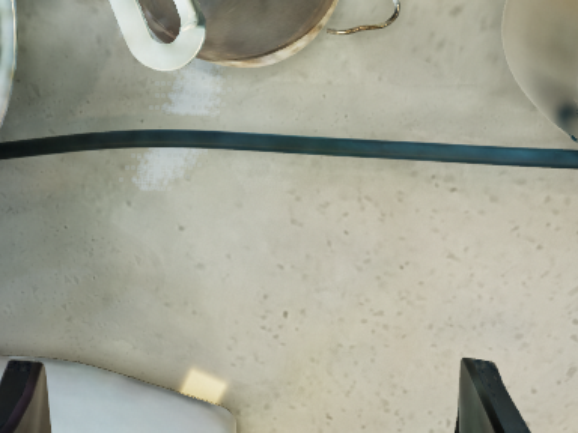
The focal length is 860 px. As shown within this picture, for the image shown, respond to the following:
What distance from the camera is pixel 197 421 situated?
432mm

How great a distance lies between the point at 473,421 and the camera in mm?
165

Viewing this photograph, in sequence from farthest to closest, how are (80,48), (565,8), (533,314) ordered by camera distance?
(533,314) → (80,48) → (565,8)

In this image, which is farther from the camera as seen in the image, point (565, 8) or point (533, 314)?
point (533, 314)

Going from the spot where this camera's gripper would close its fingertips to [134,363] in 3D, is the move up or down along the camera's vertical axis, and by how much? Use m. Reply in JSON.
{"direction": "down", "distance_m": 0.043}

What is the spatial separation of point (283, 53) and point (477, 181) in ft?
0.35

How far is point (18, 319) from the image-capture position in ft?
1.48

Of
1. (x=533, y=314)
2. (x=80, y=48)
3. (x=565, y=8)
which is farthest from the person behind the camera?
(x=533, y=314)

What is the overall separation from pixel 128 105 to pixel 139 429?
153 mm

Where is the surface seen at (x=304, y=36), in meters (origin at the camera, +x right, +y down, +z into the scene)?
(0.007, -0.080, 0.384)

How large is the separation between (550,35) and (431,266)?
15.9 centimetres

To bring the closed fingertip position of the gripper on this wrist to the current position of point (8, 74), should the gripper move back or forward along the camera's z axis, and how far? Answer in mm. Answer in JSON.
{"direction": "forward", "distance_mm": 136}

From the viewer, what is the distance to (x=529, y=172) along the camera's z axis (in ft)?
1.32

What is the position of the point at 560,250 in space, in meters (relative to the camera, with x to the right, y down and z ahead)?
(0.129, 0.016, 0.414)

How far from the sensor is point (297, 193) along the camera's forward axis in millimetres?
415

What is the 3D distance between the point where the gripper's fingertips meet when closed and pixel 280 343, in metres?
0.25

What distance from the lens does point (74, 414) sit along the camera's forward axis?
0.40 metres

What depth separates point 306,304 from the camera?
43.5 centimetres

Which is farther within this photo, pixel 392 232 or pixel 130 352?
pixel 130 352

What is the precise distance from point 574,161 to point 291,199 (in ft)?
0.42

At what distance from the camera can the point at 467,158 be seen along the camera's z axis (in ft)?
1.25

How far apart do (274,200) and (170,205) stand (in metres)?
0.05

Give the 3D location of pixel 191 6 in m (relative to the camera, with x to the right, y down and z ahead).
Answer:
(-0.031, -0.067, 0.276)

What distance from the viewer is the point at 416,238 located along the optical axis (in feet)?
1.37

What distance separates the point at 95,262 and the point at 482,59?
21.2 cm

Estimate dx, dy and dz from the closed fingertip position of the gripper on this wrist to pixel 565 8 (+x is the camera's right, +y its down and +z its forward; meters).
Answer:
(0.097, -0.102, 0.091)
